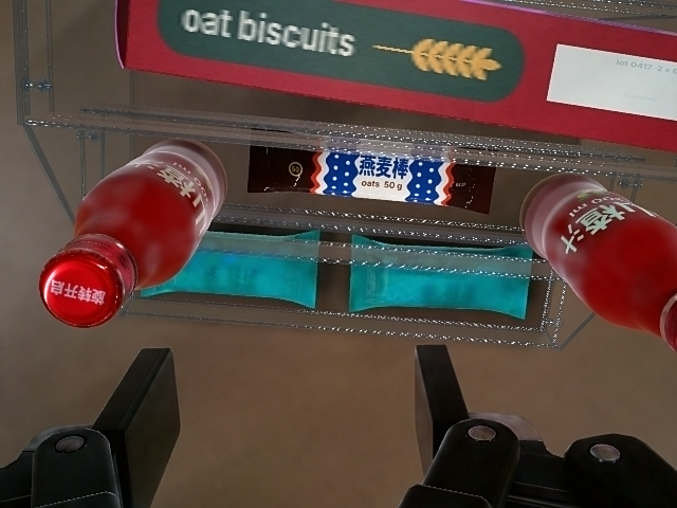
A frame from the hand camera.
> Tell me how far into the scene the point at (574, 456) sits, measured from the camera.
0.112 m
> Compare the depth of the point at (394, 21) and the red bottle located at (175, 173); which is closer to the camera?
the point at (394, 21)
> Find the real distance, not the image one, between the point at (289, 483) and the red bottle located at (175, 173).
0.327 m
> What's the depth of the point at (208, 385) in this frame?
0.541 m
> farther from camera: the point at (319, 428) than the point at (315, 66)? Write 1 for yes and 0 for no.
1
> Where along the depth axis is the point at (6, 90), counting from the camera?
0.476 m
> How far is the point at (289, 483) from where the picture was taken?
0.567 m
